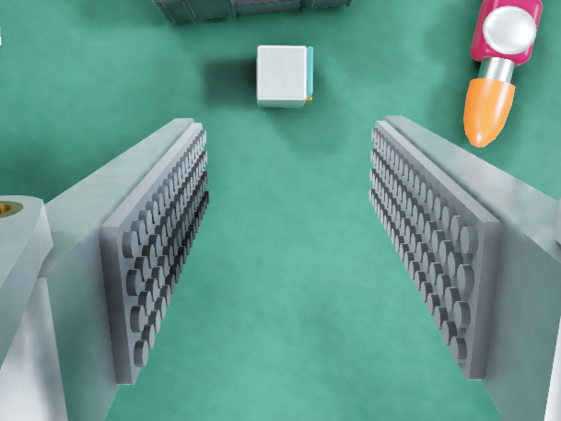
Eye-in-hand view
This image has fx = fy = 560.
(1) Could you estimate how far the small cube at (293,75) is from the camera?
Solution: 0.163 m.
(2) Is it the case that point (413,131) lies farther from the camera than point (10,175)? (Y/N)
Solution: N.
(3) How far does point (134,342) lie from the point of view of this shot?
Solution: 0.068 m.
(4) I'd like the distance from the camera to point (432,94).
Solution: 0.181 m.
(5) Say the depth of point (356,228).
Solution: 0.183 m.
(6) Could you work out the distance between point (337,96) and the small cube at (293,75)?
Solution: 0.023 m.
(7) Work out how far point (393,62) is from the camera's viewpoint.
Solution: 0.180 m.
(8) how far is point (393,62) from point (134,342) in real life
Solution: 0.139 m.
